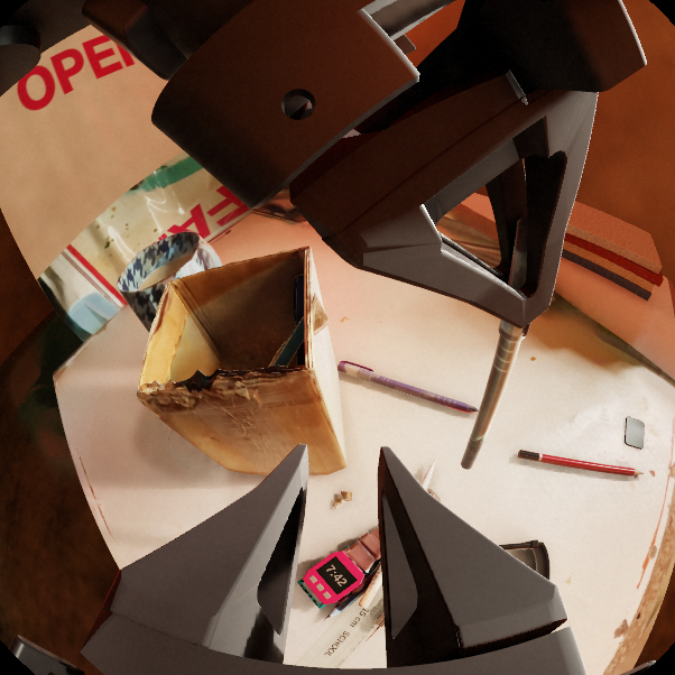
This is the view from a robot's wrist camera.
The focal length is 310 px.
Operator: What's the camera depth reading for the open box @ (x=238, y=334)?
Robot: 11.2 inches
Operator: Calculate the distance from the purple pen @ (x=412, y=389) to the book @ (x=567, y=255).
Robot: 15.3 inches
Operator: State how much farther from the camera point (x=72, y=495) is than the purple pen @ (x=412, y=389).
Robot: 25.2 inches
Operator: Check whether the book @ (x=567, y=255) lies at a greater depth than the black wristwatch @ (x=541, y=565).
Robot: yes
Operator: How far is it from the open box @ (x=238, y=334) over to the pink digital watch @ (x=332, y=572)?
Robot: 8.9 inches
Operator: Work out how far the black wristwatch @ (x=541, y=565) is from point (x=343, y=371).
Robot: 11.1 inches
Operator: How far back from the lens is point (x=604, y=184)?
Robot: 24.3 inches
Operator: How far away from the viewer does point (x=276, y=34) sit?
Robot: 0.6 inches
